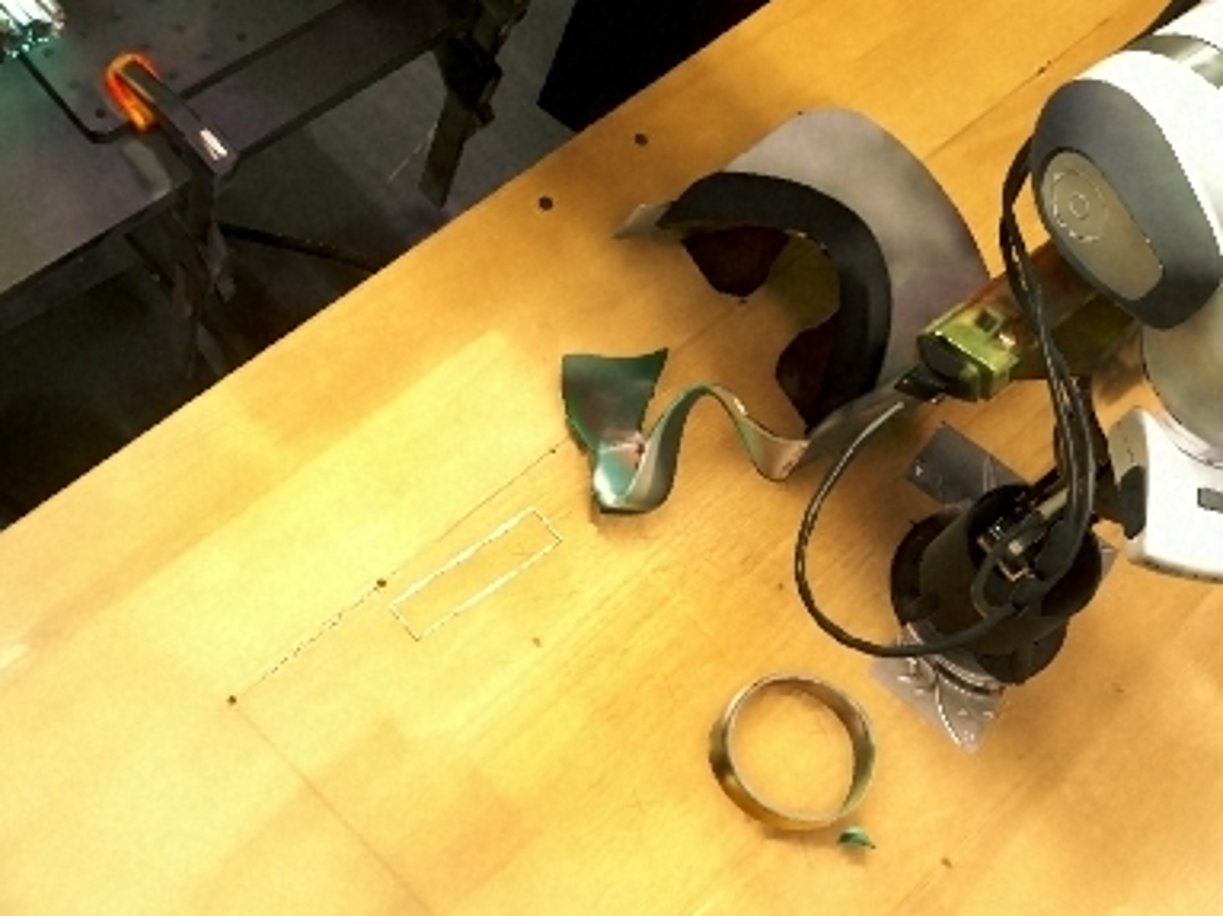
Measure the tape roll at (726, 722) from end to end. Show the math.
Real size ≈ 8.7 cm
Endpoints: (709, 751), (874, 751)
Size in the image = 874 - 709 = 165 px
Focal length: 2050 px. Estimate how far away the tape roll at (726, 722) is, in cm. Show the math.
Distance = focal length × real size / size in the image = 2050 × 8.7 / 165 = 108.1 cm
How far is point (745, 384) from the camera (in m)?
1.175
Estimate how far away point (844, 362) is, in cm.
112.9
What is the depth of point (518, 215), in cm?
119.5
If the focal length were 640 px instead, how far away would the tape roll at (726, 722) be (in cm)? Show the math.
Distance = focal length × real size / size in the image = 640 × 8.7 / 165 = 33.7 cm
